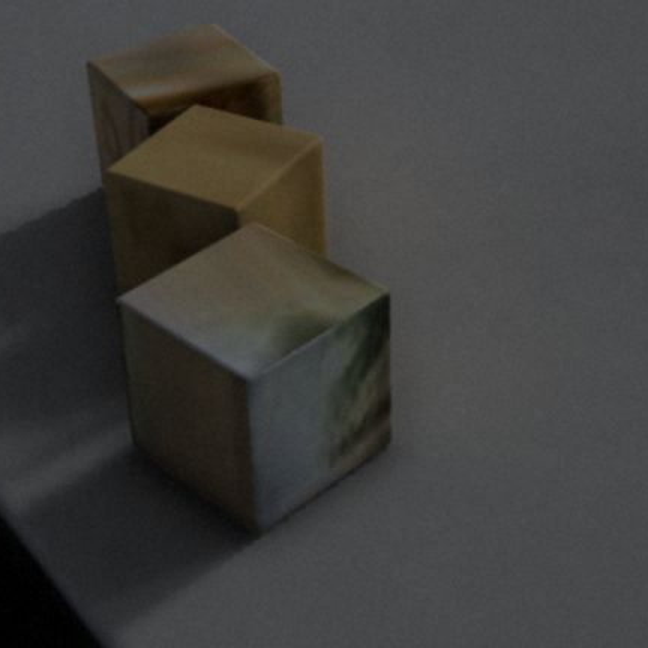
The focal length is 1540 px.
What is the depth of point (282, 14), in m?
0.40
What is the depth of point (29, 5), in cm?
41.8
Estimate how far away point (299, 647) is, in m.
0.22
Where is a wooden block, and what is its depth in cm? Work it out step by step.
Pixel: (255, 354)
Opposite edges: (184, 259), (337, 478)
Span in the image = √((337 - 184)² + (478 - 259)²) = 267 px
Actual span ≈ 4.3 cm
Distance = focal length · actual span / span in the image = 1540 · 4.3 / 267 = 24.8 cm
